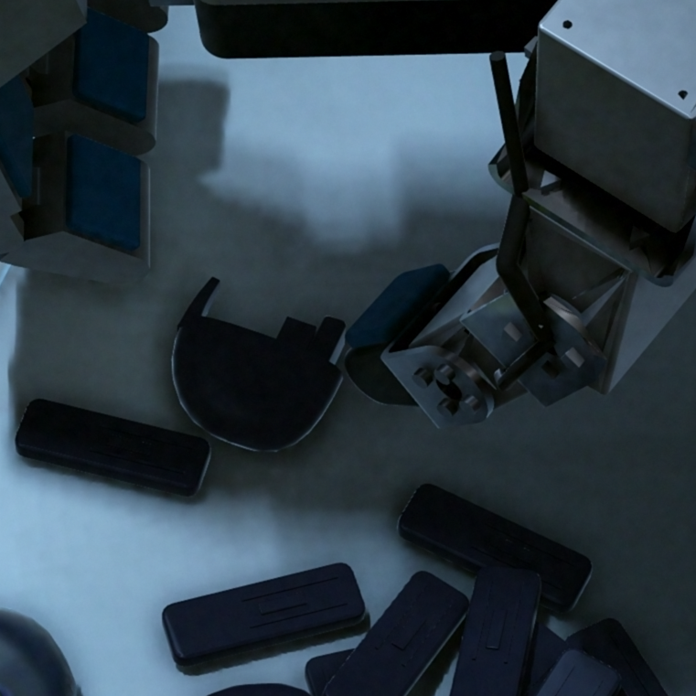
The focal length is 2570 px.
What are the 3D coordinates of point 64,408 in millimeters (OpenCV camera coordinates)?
(-62, 13, 559)

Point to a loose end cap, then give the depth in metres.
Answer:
(247, 412), 0.554 metres

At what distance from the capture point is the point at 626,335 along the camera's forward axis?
0.457 meters

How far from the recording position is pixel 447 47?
45.6 centimetres

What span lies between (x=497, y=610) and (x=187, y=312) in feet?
0.325

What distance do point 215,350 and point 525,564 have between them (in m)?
0.083

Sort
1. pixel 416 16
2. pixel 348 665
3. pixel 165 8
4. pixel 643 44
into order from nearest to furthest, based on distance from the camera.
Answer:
1. pixel 643 44
2. pixel 416 16
3. pixel 348 665
4. pixel 165 8

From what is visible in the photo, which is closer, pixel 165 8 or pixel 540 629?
pixel 540 629

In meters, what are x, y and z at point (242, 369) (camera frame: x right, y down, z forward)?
(-0.023, 0.005, 0.559)

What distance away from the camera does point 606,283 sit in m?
0.445

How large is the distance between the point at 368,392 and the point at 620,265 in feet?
0.372

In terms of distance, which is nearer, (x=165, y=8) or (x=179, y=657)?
(x=179, y=657)

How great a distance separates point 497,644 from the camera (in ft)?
1.721

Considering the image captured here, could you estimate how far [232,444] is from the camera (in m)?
0.559

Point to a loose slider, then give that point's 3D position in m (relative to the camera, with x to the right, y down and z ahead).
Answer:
(408, 637), at (0.012, 0.059, 0.527)

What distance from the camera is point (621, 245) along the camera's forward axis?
437 mm

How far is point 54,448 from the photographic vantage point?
55.3 centimetres

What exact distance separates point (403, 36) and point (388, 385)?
0.101 m

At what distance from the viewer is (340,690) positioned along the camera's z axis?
51.5 centimetres
